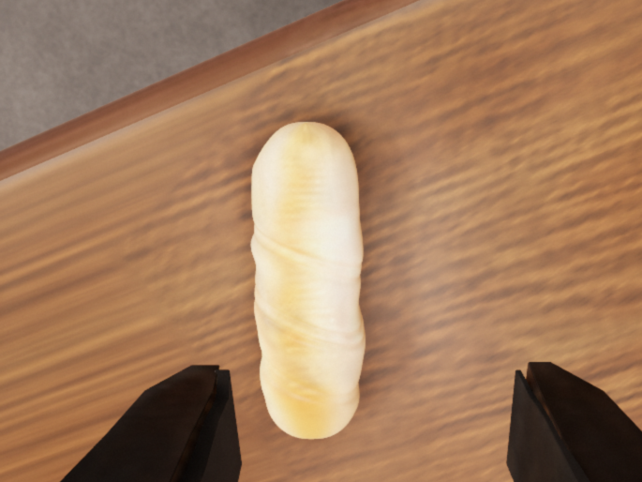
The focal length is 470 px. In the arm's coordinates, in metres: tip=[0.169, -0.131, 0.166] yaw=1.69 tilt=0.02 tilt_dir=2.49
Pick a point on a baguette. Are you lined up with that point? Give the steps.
Baguette: at (296, 374)
Where the gripper would land: (365, 251)
Gap right in the picture ~ -0.020 m
Gap up in the picture ~ -0.027 m
Picture right, in the arm's axes = (cos(yaw), sin(yaw)) = (cos(1.69), sin(1.69)) = (-0.119, 0.993)
Picture up, in the arm's axes = (-sin(yaw), cos(yaw)) = (-0.993, -0.119)
Move = gap right * picture right + gap up * picture up = -0.020 * (-0.119, 0.993) + (-0.027) * (-0.993, -0.119) = (0.029, -0.017) m
Goal = tip + move = (0.169, -0.131) + (0.029, -0.017) = (0.198, -0.148) m
Distance to move = sqrt(0.029**2 + (-0.017)**2) = 0.034 m
Lined up (within 0.02 m)? 0.034 >= 0.02, so no
